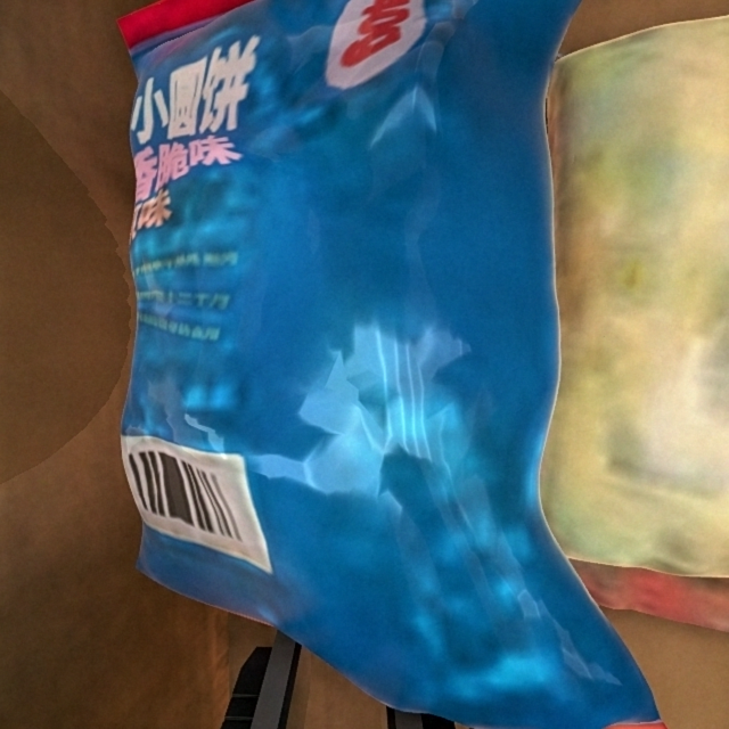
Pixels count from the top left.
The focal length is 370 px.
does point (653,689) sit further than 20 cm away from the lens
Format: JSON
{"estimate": false}

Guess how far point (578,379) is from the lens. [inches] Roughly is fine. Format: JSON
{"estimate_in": 3}

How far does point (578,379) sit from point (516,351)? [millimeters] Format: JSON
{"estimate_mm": 36}

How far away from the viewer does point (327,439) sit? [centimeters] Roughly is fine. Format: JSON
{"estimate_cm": 6}

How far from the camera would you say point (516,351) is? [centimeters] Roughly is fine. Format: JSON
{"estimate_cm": 6}

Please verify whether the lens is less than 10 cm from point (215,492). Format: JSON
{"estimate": true}

